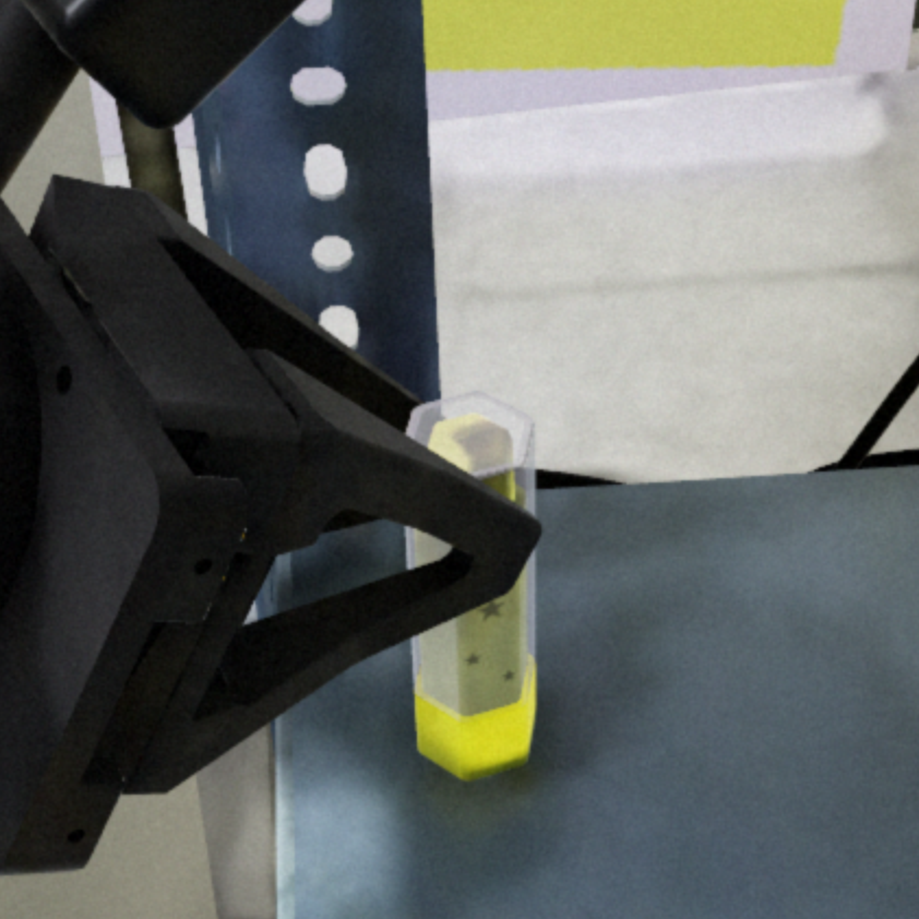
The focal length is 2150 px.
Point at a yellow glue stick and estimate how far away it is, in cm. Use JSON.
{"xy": [496, 736], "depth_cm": 38.8}
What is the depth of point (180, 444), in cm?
27.6
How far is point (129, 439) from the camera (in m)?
0.264
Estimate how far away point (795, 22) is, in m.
2.151
